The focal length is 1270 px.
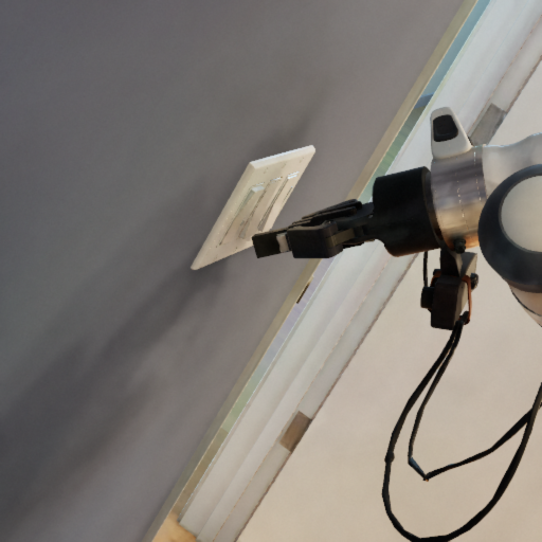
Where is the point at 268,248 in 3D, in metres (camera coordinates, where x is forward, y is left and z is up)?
(1.184, 0.002, 0.021)

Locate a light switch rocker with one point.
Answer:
[289, 183]

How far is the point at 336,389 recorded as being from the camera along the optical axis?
251.6 centimetres

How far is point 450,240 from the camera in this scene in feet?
3.63

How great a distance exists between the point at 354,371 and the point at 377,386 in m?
0.06

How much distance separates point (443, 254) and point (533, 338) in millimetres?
1276

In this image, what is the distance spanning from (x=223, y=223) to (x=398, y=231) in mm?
155

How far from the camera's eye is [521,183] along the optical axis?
97.2 centimetres

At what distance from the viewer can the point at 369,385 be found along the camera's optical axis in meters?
2.49

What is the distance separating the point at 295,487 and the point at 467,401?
1.368 ft

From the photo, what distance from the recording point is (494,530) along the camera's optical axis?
2442mm

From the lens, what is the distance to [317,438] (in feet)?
8.38

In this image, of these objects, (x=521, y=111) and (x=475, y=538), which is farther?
(x=475, y=538)

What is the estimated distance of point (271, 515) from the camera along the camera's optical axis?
2.63m

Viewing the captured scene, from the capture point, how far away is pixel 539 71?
2.25 metres

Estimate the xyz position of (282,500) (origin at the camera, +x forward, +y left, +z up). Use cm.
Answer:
(261.0, -2.3, -47.2)

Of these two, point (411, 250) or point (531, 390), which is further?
point (531, 390)

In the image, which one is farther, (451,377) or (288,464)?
(288,464)
